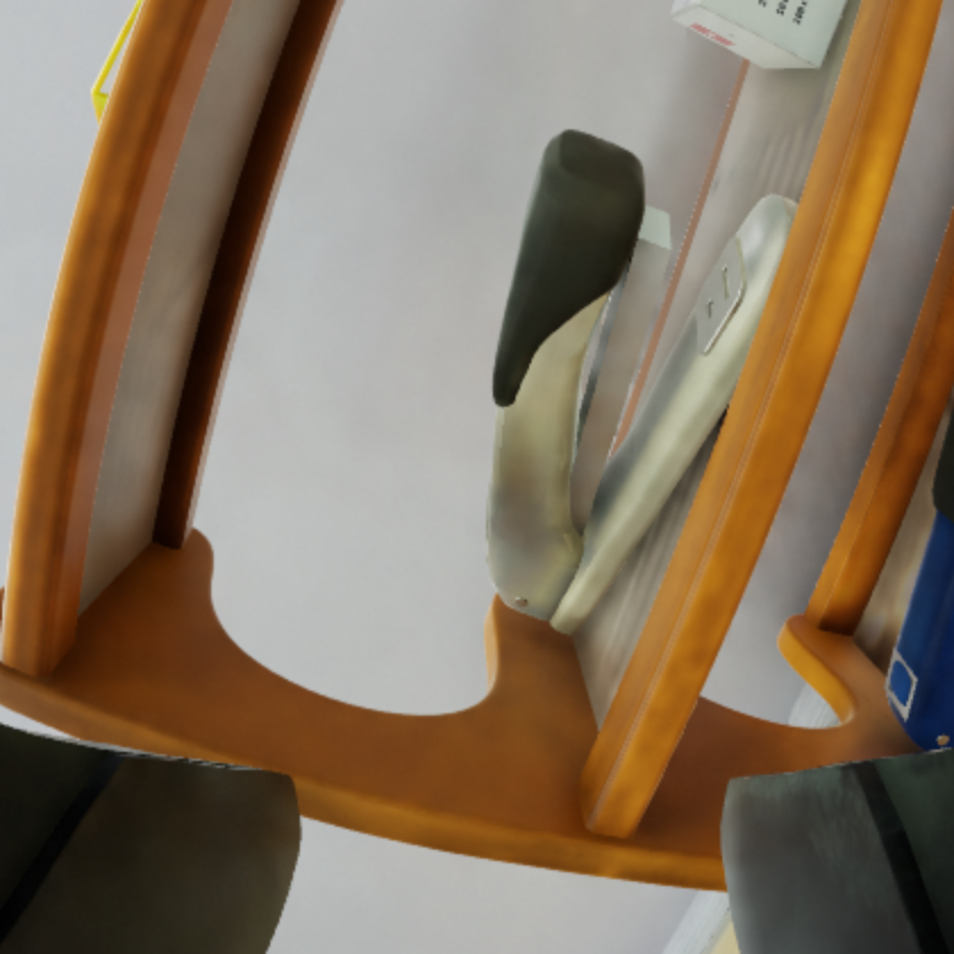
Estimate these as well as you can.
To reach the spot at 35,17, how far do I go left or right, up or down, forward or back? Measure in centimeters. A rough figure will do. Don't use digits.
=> twenty-two centimetres to the left, then fifteen centimetres up, then twenty-five centimetres forward
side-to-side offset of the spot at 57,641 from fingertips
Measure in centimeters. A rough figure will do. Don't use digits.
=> ten centimetres to the left
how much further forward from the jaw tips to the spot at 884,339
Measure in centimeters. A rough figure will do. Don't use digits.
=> twenty-eight centimetres
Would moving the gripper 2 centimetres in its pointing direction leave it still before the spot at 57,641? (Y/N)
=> Y
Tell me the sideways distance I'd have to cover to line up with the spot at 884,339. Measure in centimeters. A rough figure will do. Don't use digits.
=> sixteen centimetres to the right
